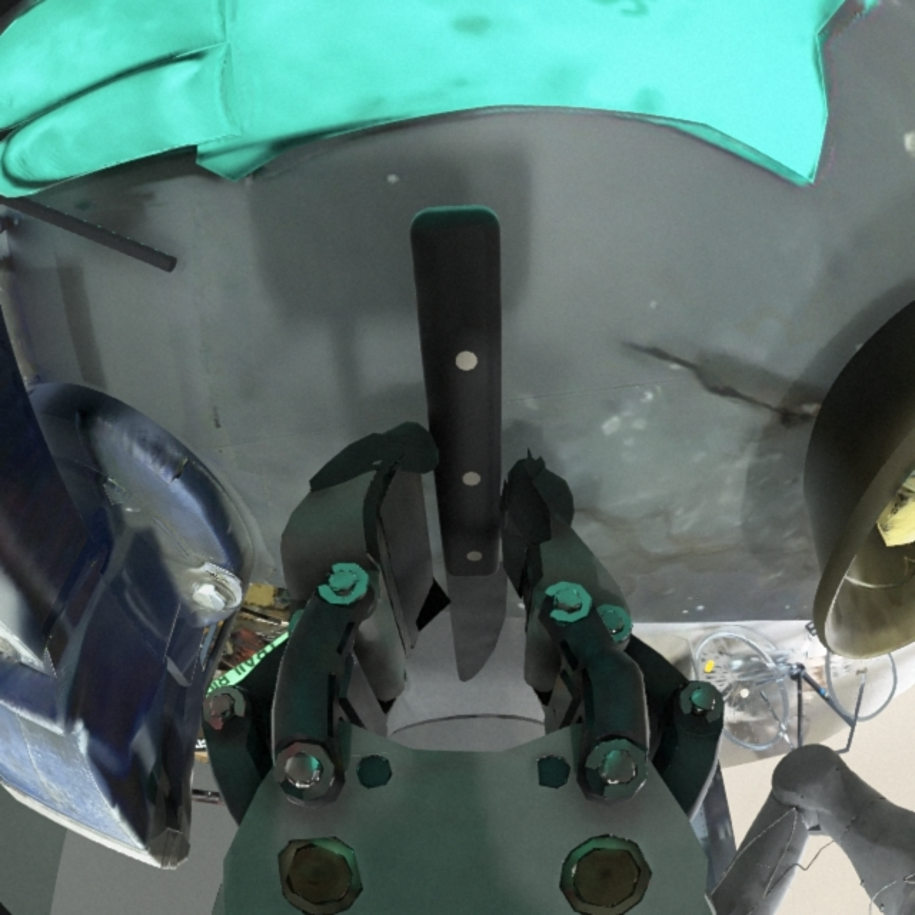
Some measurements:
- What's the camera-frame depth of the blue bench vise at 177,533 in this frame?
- 16.3 centimeters.
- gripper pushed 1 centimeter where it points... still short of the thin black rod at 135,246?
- Yes.
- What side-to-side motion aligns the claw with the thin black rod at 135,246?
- 9.6 centimeters left.
